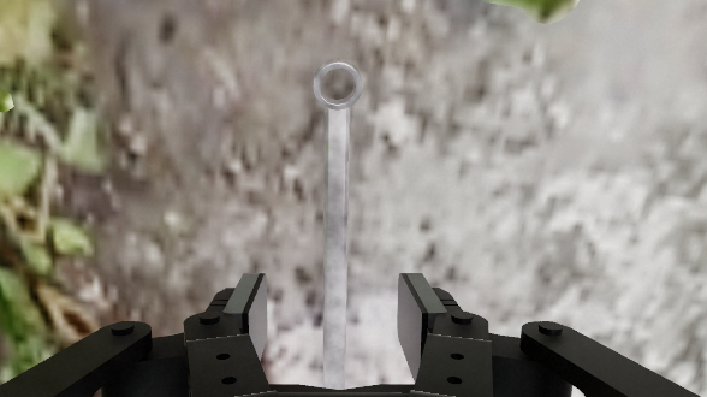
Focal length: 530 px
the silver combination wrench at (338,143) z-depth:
18.2 cm
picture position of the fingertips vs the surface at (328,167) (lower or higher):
lower
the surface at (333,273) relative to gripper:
0.1 cm right; 0.1 cm up; 3.2 cm forward
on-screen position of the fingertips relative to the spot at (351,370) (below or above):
above
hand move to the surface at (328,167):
0.1 cm left; 4.1 cm up; 2.7 cm forward
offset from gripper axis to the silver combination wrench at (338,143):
0.2 cm right; 4.9 cm up
